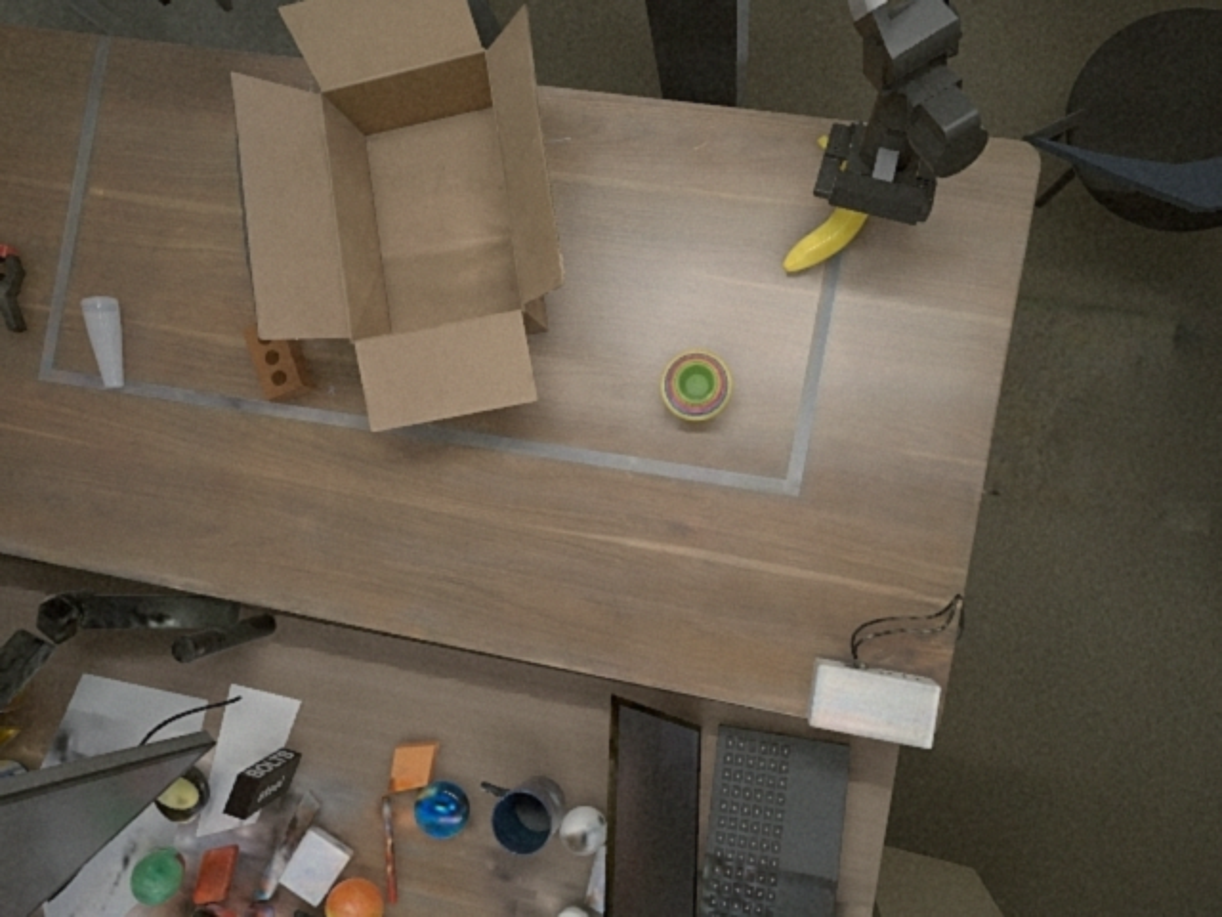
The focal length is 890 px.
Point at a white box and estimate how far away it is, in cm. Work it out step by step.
Pixel: (892, 711)
Edge pixels: (809, 689), (937, 713)
Size in the image = √((937 - 809)² + (713 - 689)²) = 130 px
Real size ≈ 14.4 cm
Distance = focal length × real size / size in the image = 890 × 14.4 / 130 = 98.6 cm
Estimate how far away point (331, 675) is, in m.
1.344
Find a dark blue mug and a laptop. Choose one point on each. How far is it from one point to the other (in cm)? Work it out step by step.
Dark blue mug: at (516, 824), depth ≈ 126.9 cm
Laptop: at (793, 795), depth ≈ 122.9 cm
Gap across the image ≈ 39.0 cm
Depth gap = 126.9 - 122.9 = 4.0 cm
Straight-line distance = √(gap across the image² + depth gap²) = √(39.0² + 4.0²) = 39.2 cm
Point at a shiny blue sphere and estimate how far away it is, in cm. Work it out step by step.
Pixel: (451, 810)
Edge pixels: (442, 781), (442, 838)
Size in the image = 838 - 781 = 57 px
Real size ≈ 7.9 cm
Distance = focal length × real size / size in the image = 890 × 7.9 / 57 = 123.4 cm
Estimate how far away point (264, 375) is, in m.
1.154
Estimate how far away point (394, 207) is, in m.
1.173
